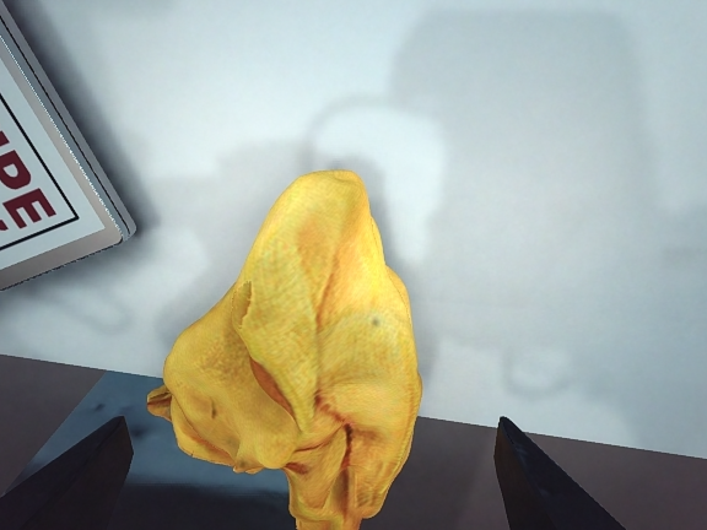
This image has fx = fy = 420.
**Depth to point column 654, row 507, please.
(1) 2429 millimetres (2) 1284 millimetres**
(2)

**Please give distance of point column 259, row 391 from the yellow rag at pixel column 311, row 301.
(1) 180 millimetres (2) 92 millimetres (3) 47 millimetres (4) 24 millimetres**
(3)

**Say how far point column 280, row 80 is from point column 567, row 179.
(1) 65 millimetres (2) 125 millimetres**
(2)

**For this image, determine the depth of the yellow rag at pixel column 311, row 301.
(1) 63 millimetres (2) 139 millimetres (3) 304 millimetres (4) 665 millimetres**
(2)

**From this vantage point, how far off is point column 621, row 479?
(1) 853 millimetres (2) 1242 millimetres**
(2)

